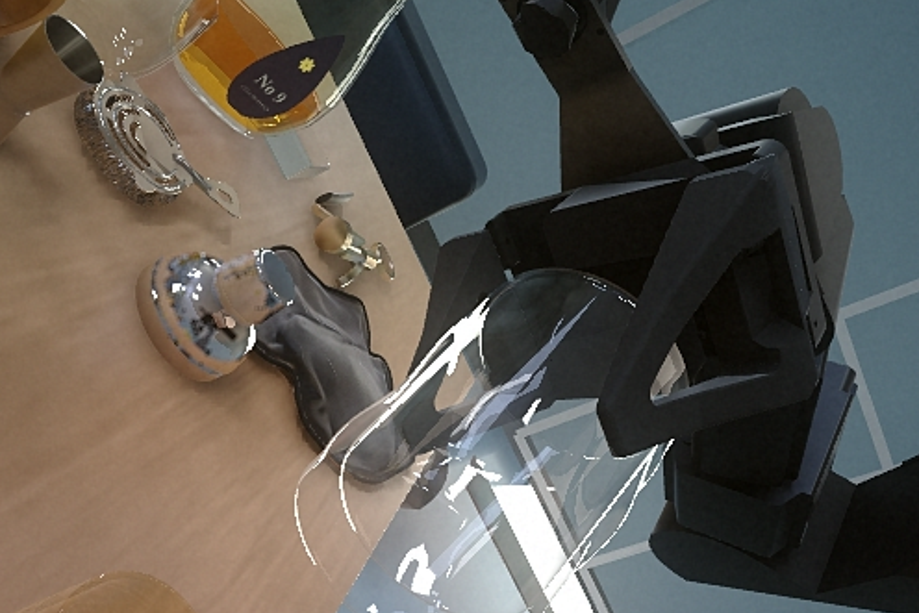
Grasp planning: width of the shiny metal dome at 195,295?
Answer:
It measures about 8.5 cm.
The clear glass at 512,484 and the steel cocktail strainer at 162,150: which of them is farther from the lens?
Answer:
That's the steel cocktail strainer.
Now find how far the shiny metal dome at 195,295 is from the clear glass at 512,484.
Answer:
Just about 38.2 cm.
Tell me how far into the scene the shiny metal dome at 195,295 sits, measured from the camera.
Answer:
Close to 49.2 cm.
